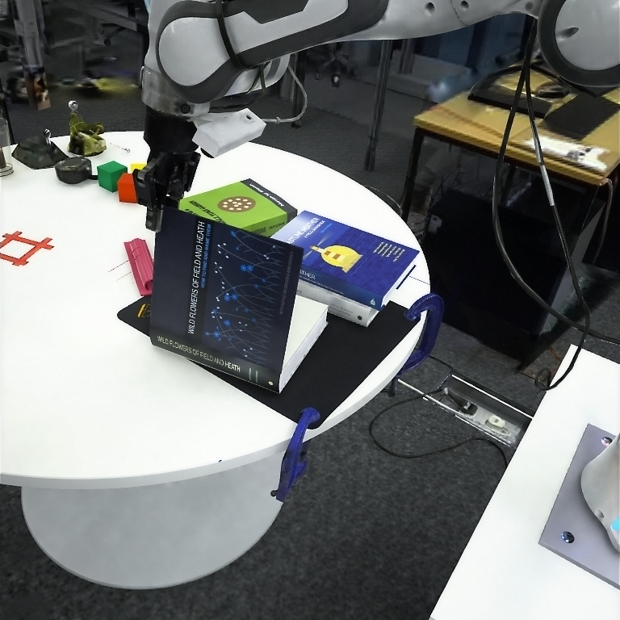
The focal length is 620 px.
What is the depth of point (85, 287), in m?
1.16
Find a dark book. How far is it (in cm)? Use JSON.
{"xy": [211, 312], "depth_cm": 95.7}
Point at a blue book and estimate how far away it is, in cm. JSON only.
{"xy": [331, 245], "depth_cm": 120.6}
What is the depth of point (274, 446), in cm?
90.7
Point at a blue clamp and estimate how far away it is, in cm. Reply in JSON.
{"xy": [292, 470], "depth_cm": 93.0}
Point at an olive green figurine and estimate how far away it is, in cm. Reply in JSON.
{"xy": [81, 137], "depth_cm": 158.1}
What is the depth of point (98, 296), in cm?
114.2
